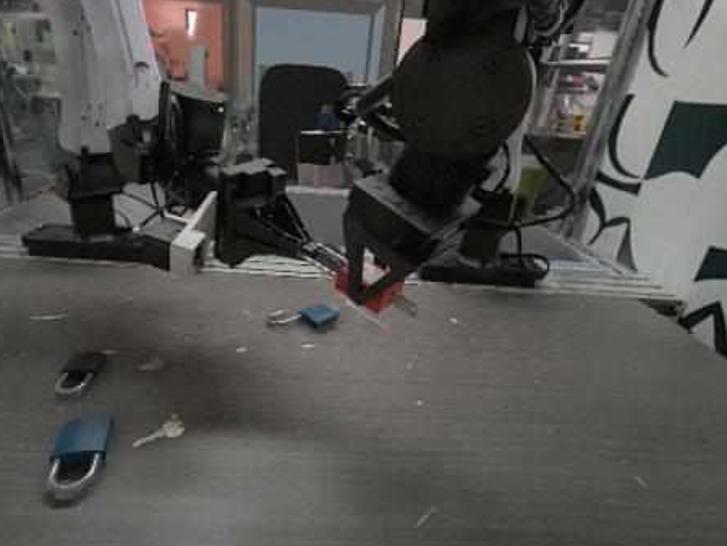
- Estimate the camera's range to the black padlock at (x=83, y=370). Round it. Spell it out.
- Thirty-six centimetres.
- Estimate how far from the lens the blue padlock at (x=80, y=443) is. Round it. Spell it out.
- Twenty-nine centimetres.
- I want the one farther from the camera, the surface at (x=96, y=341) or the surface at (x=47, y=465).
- The surface at (x=96, y=341).
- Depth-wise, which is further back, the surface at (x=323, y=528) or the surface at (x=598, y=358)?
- The surface at (x=598, y=358).
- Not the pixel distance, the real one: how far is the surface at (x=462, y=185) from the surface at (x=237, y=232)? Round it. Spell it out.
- Twenty-two centimetres.
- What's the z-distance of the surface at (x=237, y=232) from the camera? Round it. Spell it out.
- Thirty-nine centimetres.
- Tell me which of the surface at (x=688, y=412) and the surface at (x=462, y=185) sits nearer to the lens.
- The surface at (x=462, y=185).
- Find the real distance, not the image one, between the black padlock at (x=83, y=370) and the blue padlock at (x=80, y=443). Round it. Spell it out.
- Nine centimetres.
